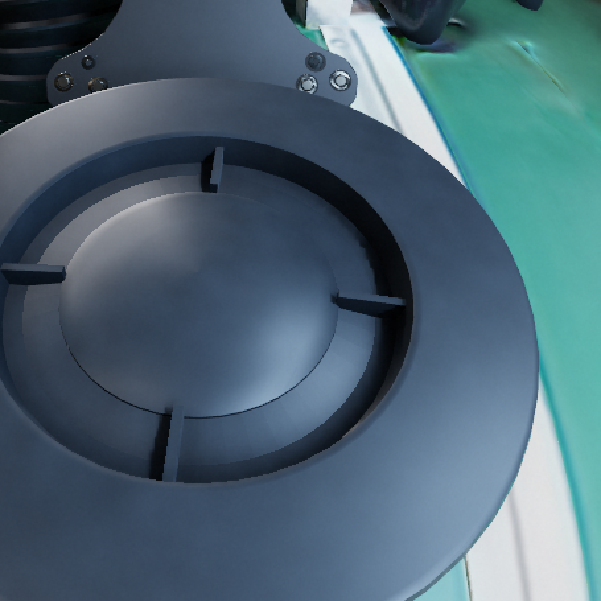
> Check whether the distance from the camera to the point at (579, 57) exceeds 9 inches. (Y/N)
Y
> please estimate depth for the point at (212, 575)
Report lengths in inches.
Around 2.3 inches.
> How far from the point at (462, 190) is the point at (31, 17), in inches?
Straight line: 7.0 inches.
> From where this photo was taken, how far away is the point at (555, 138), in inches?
Roughly 12.7 inches from the viewpoint.
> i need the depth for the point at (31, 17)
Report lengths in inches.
It's roughly 7.3 inches from the lens.
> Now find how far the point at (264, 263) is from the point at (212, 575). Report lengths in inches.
Approximately 1.9 inches.
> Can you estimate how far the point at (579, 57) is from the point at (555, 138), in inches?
About 6.3 inches.
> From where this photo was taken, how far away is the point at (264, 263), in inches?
The point at (264, 263) sits about 3.5 inches away.
